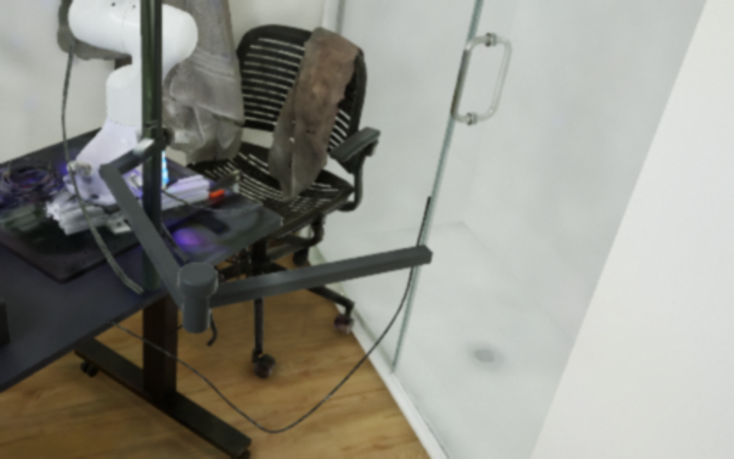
**Which is nearest the camera out of the spot at (211, 55) and the spot at (575, 423)?
A. the spot at (211, 55)
B. the spot at (575, 423)**
B. the spot at (575, 423)

**Which is nearest the camera out of the spot at (132, 201) and the coil @ (9, 197)?
A. the coil @ (9, 197)
B. the spot at (132, 201)**
B. the spot at (132, 201)

**Which is nearest the camera out of the brown towel @ (314, 99) and the spot at (111, 300)?
A. the spot at (111, 300)
B. the brown towel @ (314, 99)**
A. the spot at (111, 300)

**Which is nearest the camera out of the spot at (271, 343) and the spot at (68, 334)?
A. the spot at (68, 334)
B. the spot at (271, 343)**
A. the spot at (68, 334)

**what depth is the spot at (617, 403) at
A. 4ft
B. 9ft
C. 1ft
D. 2ft**
A. 4ft

**Tell me how far it is between the brown towel @ (314, 99) and the coil @ (9, 197).
A. 9ft
B. 6ft
C. 3ft
D. 14ft**
C. 3ft

